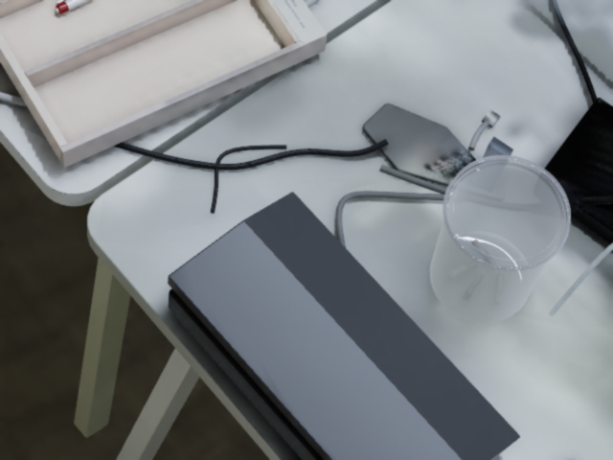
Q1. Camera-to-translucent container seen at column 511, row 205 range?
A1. 1.67 metres.

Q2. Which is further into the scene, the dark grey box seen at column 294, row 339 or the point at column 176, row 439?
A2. The point at column 176, row 439.

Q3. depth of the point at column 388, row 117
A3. 1.85 metres.

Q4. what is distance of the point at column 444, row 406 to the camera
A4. 1.67 metres.

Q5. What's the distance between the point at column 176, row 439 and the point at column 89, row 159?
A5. 0.73 metres.

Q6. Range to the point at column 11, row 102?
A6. 1.82 metres.

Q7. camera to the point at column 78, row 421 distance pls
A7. 2.43 metres.

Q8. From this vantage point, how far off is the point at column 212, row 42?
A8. 1.86 metres.

